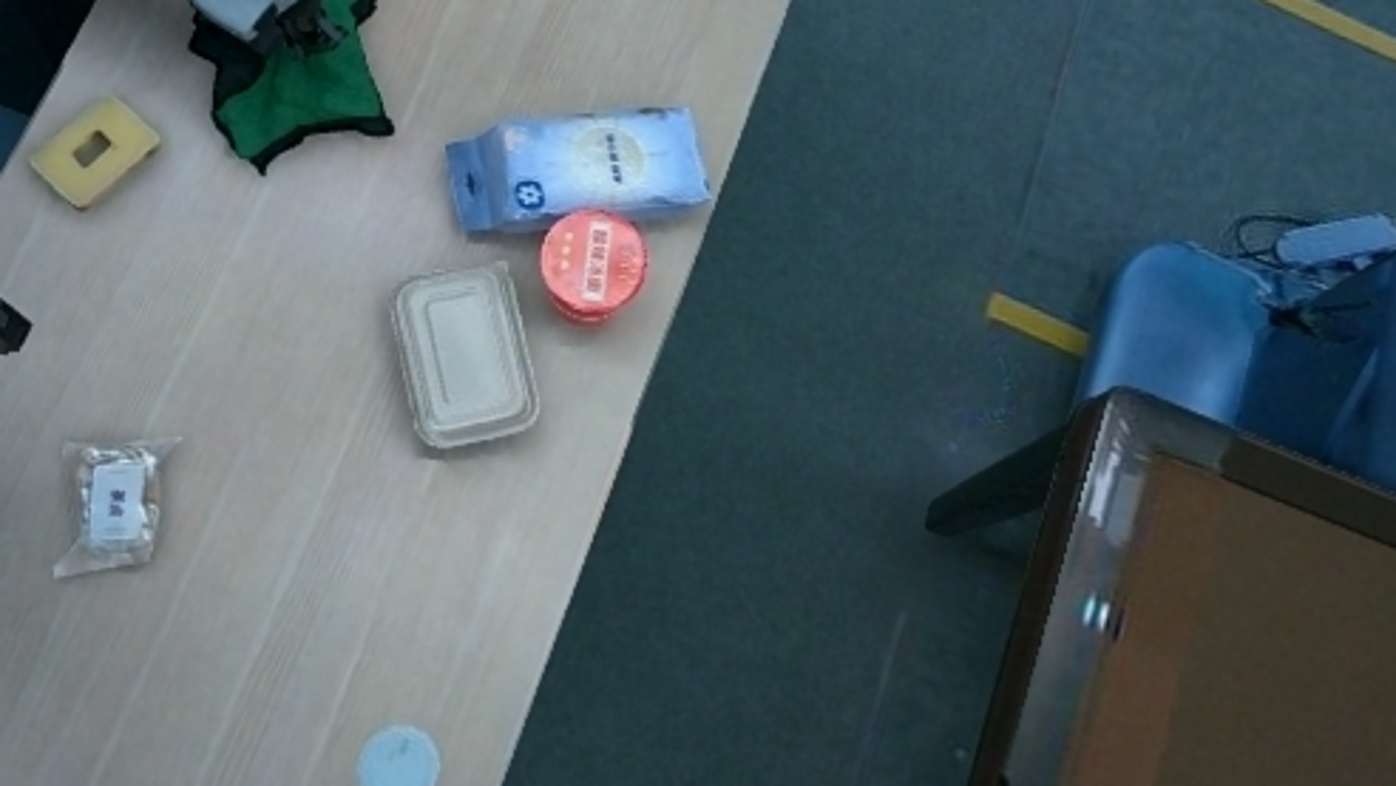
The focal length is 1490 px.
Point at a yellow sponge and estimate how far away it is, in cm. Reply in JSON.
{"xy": [100, 183], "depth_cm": 153.0}
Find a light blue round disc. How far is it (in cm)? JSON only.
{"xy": [398, 770], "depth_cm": 144.8}
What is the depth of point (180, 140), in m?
1.579
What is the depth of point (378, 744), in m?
1.451
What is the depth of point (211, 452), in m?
1.497
